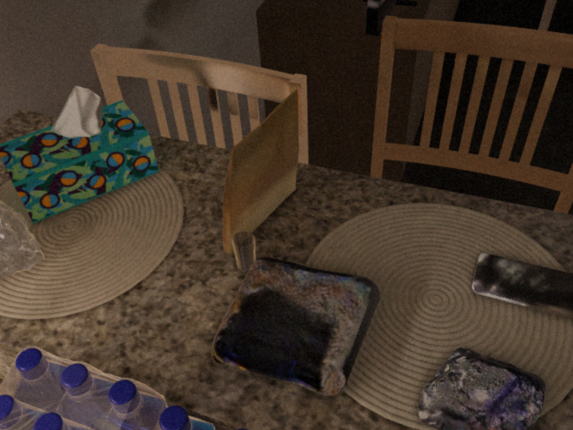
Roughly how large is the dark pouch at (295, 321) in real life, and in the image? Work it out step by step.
True span ≈ 16.8 cm
Edge pixels: (231, 302), (363, 341)
Span in the image = sqrt((363 - 231)^2 + (341 - 302)^2) = 138 px
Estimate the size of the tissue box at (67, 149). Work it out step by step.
True span ≈ 21.7 cm
Edge pixels: (8, 174), (138, 120)
Span in the image = sqrt((138 - 8)^2 + (174 - 120)^2) = 141 px
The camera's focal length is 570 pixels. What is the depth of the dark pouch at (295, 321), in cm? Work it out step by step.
Depth = focal length * true span / span in the image = 570 * 16.8 / 138 = 69.4 cm
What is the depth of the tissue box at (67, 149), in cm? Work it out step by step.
Depth = focal length * true span / span in the image = 570 * 21.7 / 141 = 87.7 cm
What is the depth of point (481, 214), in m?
0.855
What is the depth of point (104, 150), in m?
0.896
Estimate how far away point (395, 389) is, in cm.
67.0
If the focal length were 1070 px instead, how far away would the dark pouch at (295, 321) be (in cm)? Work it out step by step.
Depth = focal length * true span / span in the image = 1070 * 16.8 / 138 = 130.3 cm
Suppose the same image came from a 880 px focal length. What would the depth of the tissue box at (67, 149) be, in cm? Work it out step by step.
Depth = focal length * true span / span in the image = 880 * 21.7 / 141 = 135.4 cm
